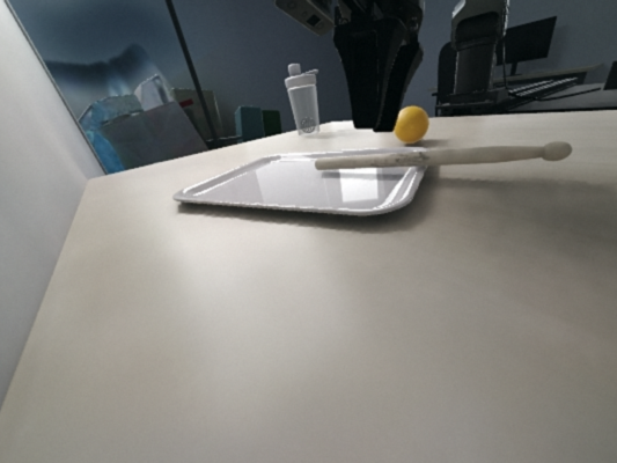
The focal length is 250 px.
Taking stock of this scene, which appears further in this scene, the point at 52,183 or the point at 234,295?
the point at 52,183

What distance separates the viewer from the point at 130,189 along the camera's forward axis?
16.07 inches

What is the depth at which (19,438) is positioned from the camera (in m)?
0.09

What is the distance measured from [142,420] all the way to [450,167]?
29.1 centimetres

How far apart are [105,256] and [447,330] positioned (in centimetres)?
23.7

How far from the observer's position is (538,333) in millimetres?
80

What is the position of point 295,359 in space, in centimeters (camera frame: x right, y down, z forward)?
(-0.4, 4.8, 9.2)

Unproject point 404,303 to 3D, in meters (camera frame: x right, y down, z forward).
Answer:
(0.043, 0.031, 0.104)

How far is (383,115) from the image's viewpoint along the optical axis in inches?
9.48

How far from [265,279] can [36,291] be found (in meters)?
0.15

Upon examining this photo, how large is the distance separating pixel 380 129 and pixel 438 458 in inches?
9.87

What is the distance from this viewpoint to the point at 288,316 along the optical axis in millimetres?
111

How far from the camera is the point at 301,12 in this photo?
22.7cm

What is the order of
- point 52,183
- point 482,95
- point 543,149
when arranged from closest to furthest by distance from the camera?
point 543,149
point 52,183
point 482,95

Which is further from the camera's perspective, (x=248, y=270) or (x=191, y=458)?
(x=248, y=270)

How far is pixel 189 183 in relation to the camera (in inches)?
14.87

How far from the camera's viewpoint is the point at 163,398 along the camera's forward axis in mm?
90

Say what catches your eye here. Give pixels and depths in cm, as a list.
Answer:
- clear shaker bottle [300, 88]: 58.5 cm
- yellow citrus fruit [413, 124]: 34.2 cm
